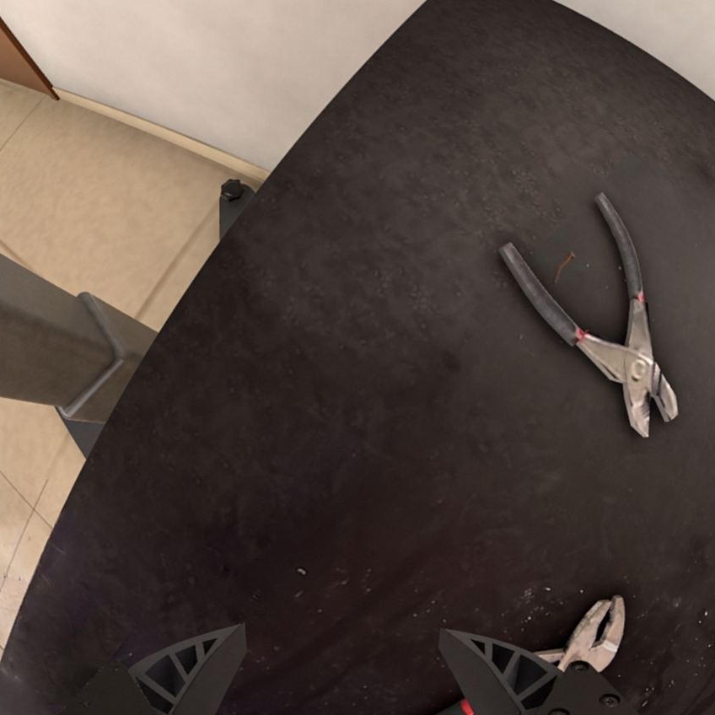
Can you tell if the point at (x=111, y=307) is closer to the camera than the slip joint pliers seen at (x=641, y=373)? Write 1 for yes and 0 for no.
0
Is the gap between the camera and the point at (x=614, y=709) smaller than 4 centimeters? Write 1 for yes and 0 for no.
0
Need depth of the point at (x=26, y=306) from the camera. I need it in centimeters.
about 29.0 centimeters
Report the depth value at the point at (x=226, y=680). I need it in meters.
about 0.124 meters
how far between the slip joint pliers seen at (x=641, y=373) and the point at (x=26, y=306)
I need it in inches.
about 18.3 inches
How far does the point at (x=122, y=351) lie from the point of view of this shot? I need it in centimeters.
about 43.8 centimeters
